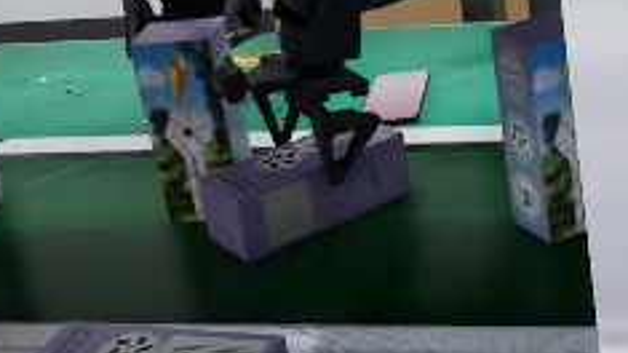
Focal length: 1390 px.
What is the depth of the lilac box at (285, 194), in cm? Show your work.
True size: about 21.0 cm
Edges: (205, 226), (405, 148)
Apparent size = sqrt((405 - 205)^2 + (226 - 148)^2) = 215 px
Depth = focal length * true size / apparent size = 1390 * 21.0 / 215 = 135.8 cm
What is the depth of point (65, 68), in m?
1.888
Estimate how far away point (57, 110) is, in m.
1.738
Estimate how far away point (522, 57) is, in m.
1.212
